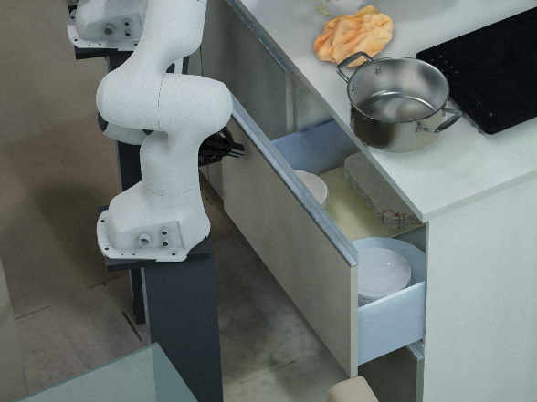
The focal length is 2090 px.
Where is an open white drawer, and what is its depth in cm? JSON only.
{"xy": [299, 240], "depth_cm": 443.6}
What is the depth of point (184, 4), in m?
3.921
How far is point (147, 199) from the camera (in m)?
4.050
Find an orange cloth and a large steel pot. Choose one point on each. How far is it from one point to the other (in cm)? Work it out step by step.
Orange cloth: pixel (340, 46), depth ≈ 454.9 cm
Large steel pot: pixel (384, 107), depth ≈ 444.2 cm
Gap in the image plane ≈ 16.4 cm
Depth gap = 454.9 − 444.2 = 10.7 cm
Straight-line distance = √(gap in the image plane² + depth gap²) = √(16.4² + 10.7²) = 19.6 cm
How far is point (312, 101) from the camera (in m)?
4.733
